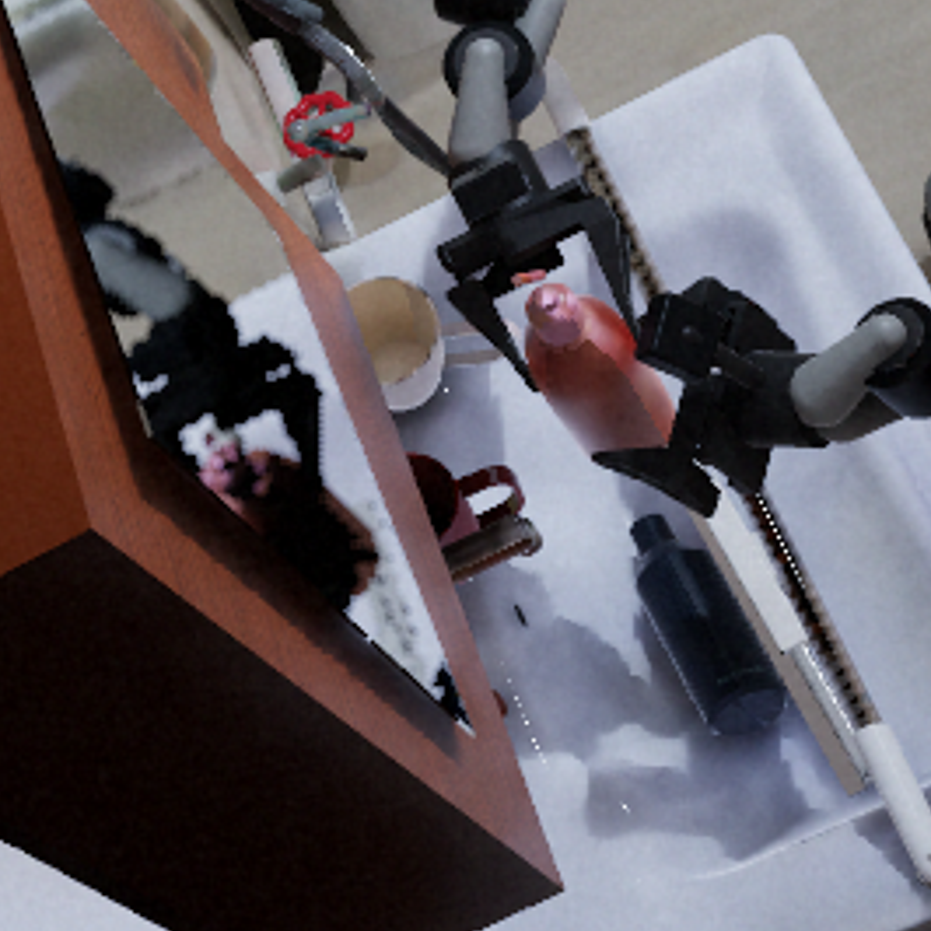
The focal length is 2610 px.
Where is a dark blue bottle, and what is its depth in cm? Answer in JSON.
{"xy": [677, 582], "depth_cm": 180.4}
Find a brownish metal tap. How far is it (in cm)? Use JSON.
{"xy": [477, 547], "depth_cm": 169.1}
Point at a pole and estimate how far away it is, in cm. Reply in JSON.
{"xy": [904, 782], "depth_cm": 157.6}
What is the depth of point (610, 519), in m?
1.903
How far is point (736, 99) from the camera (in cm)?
186.4
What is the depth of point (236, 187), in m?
1.409
